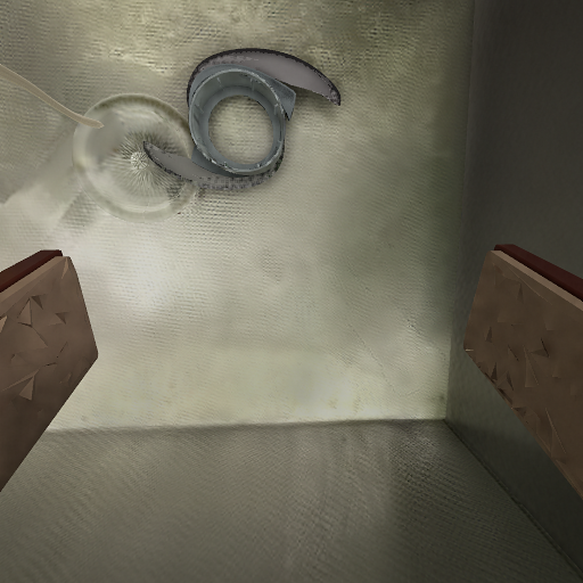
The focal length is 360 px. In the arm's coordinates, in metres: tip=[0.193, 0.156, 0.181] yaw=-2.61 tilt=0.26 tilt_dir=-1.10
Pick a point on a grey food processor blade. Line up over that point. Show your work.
Grey food processor blade: pixel (202, 93)
Going straight down, the gripper lands at: (274, 240)
Gap right in the picture ~ -0.045 m
Gap up in the picture ~ 0.096 m
Picture right, in the arm's axes = (cos(yaw), sin(yaw)) = (cos(-2.61), sin(-2.61)) = (-0.862, -0.507)
Picture up, in the arm's axes = (-sin(yaw), cos(yaw)) = (0.507, -0.862)
Move = gap right * picture right + gap up * picture up = -0.045 * (-0.862, -0.507) + 0.096 * (0.507, -0.862) = (0.087, -0.060) m
Target = tip + move = (0.193, 0.156) + (0.087, -0.060) = (0.280, 0.096) m
Length of the move = sqrt(0.087**2 + (-0.060)**2) = 0.106 m
Lined up to begin with (within 0.02 m)? 0.106 >= 0.02, so no
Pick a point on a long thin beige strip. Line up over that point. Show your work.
Long thin beige strip: pixel (24, 85)
Going straight down, the gripper lands at: (274, 240)
Gap right in the picture ~ -0.120 m
Gap up in the picture ~ 0.080 m
Picture right, in the arm's axes = (cos(yaw), sin(yaw)) = (cos(-2.61), sin(-2.61)) = (-0.862, -0.507)
Picture up, in the arm's axes = (-sin(yaw), cos(yaw)) = (0.507, -0.862)
Move = gap right * picture right + gap up * picture up = -0.120 * (-0.862, -0.507) + 0.080 * (0.507, -0.862) = (0.144, -0.008) m
Target = tip + move = (0.193, 0.156) + (0.144, -0.008) = (0.337, 0.148) m
Length of the move = sqrt(0.144**2 + (-0.008)**2) = 0.144 m
Lined up to begin with (within 0.02 m)? 0.144 >= 0.02, so no
